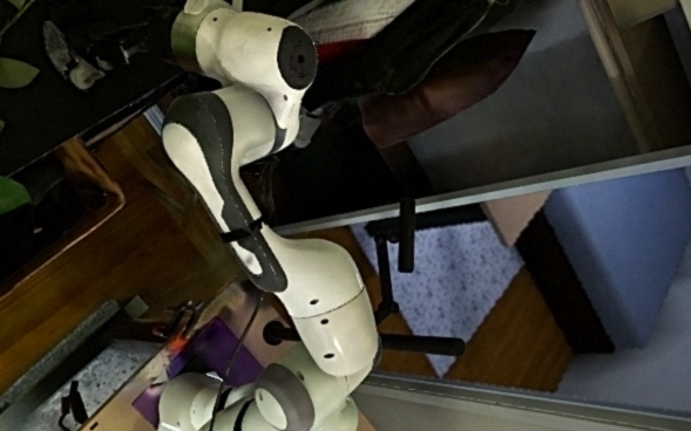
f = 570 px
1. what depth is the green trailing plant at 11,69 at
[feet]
2.6 feet.
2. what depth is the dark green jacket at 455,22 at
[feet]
4.9 feet.
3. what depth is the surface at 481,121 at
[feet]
7.4 feet.
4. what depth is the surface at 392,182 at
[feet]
8.2 feet.
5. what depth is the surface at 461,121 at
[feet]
7.6 feet.
